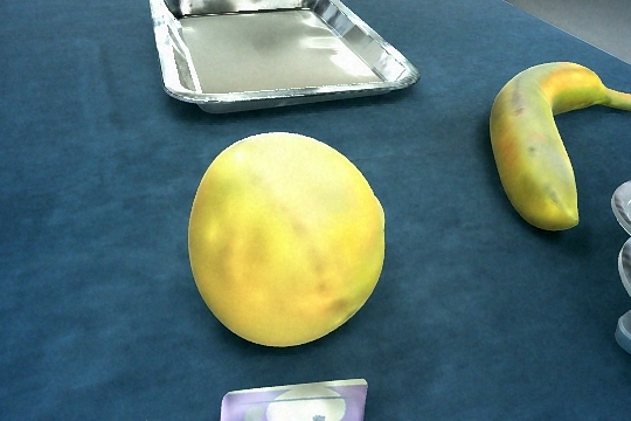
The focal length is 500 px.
Question: Do you know how wide the yellow pear is?
Answer: 69 mm.

Question: Need to know the nearer one: the yellow banana or the yellow pear.
Answer: The yellow pear.

